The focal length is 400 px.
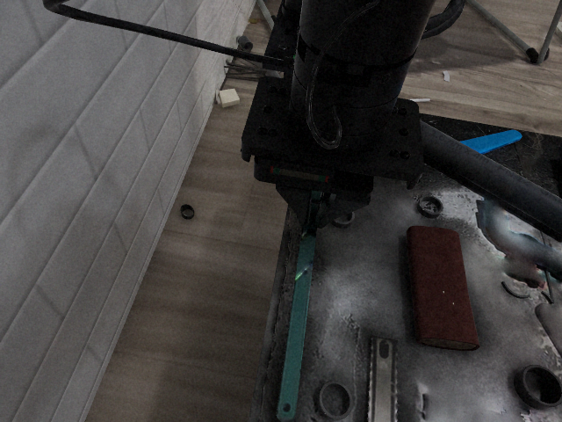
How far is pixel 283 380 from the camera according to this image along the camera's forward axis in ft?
0.78

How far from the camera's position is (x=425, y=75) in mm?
977

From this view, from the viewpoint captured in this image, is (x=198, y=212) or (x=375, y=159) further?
(x=198, y=212)

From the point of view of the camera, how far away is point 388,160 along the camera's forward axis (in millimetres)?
218

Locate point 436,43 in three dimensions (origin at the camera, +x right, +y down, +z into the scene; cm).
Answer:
(42.5, -45.6, 107.8)

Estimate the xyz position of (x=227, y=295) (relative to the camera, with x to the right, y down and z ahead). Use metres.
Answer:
(-0.077, 0.122, 0.571)

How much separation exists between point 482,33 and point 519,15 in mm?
218

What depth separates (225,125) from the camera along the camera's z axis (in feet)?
2.60

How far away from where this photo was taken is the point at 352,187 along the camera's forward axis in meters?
0.23

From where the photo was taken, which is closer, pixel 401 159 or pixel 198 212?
pixel 401 159

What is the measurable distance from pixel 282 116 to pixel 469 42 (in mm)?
1093

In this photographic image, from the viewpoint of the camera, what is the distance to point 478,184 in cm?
37.5

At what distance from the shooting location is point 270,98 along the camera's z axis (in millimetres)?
241

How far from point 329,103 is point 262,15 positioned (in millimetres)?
1019

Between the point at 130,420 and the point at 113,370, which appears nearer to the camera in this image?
the point at 130,420

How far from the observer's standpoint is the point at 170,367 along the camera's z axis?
0.50 meters

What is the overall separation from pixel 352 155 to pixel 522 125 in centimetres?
85.5
